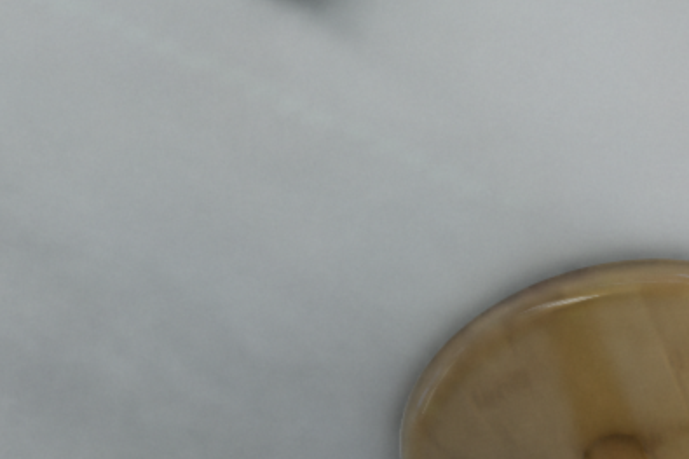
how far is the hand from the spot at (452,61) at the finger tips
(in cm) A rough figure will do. about 17 centimeters
